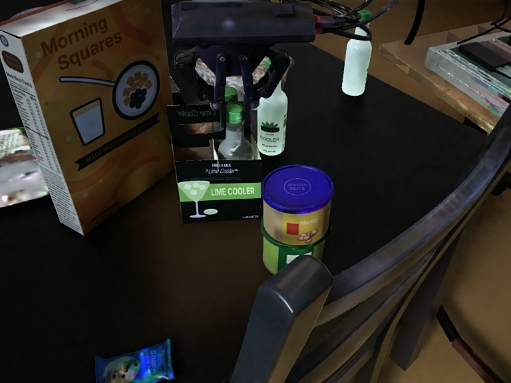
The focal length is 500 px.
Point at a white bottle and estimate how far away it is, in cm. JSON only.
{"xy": [351, 73], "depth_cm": 98.6}
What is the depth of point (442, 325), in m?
1.390
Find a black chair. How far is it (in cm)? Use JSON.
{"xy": [284, 320], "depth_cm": 29.7}
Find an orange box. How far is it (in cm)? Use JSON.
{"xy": [75, 109], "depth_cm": 60.1}
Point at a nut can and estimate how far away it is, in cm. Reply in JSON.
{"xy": [305, 200], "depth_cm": 59.1}
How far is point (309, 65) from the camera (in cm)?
110.3
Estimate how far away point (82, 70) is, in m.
0.587
